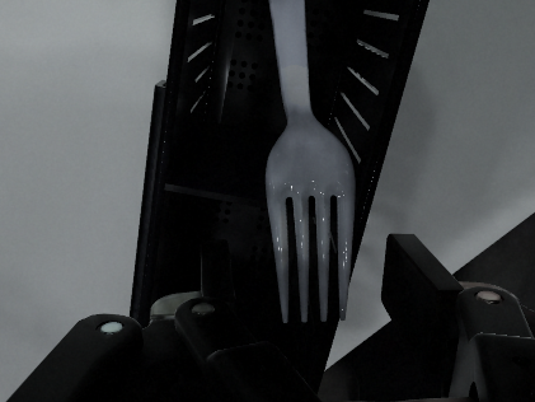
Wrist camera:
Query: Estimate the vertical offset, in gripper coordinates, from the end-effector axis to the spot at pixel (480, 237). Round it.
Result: 3cm down.
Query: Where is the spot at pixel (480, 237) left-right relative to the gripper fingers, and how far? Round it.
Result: 11cm right.
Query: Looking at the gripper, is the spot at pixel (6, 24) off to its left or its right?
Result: Left.
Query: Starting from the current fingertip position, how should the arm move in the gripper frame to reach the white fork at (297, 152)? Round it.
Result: 0cm left, 3cm up and 1cm forward.
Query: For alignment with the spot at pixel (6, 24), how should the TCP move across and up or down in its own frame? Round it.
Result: 11cm left and 6cm up.
